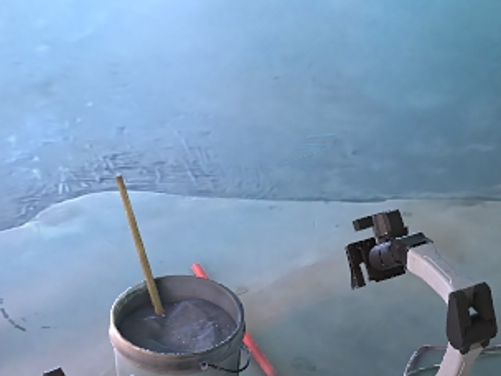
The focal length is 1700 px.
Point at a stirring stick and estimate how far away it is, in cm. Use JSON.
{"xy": [149, 284], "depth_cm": 377.3}
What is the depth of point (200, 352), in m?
3.578
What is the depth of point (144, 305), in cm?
379.6
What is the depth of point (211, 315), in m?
3.773
